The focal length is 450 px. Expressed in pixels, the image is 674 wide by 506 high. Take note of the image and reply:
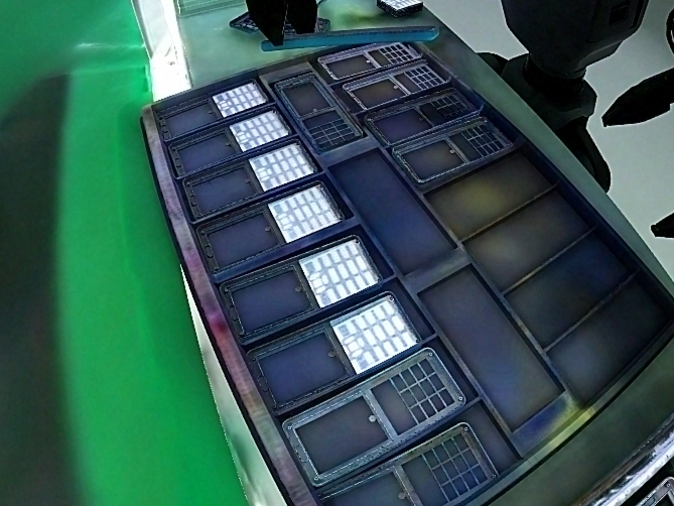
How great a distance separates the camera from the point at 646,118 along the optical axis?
0.245m

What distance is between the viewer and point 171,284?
0.392 m

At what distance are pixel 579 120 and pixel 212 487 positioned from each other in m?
0.636

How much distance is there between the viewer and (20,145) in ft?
1.616

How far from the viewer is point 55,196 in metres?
0.446

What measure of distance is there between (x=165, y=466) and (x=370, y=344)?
0.618ft

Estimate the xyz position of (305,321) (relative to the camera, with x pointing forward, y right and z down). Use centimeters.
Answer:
(36.1, -2.5, 5.5)

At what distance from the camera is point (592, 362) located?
1.112ft

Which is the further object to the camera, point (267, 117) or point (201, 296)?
point (267, 117)

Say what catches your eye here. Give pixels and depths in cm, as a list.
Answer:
- white upright post [145, 13]: 50.3 cm
- slotted work tray [572, 301]: 37.0 cm

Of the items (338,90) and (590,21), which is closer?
(590,21)

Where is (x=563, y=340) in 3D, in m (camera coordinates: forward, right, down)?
(0.351, 0.193, 0.079)

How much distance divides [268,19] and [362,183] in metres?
0.194

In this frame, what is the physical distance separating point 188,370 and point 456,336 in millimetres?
220

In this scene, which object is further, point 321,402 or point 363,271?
point 363,271

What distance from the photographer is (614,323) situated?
0.357 meters

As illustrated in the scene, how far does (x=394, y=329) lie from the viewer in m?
0.358

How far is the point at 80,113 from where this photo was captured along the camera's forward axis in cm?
52.2
